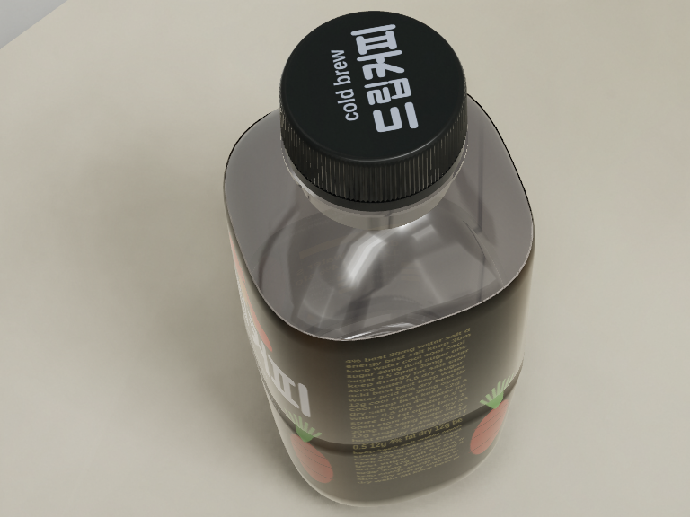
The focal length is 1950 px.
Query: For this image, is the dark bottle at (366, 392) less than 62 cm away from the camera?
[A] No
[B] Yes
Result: [B]
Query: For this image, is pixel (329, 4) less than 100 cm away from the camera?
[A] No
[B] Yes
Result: [B]
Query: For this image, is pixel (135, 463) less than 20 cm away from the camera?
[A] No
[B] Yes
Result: [A]
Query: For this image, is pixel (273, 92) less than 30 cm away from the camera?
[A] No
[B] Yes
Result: [A]
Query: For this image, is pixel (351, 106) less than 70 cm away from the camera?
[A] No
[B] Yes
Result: [B]
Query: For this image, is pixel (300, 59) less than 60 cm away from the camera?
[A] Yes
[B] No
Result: [A]
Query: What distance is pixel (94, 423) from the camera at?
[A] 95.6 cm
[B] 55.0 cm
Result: [B]
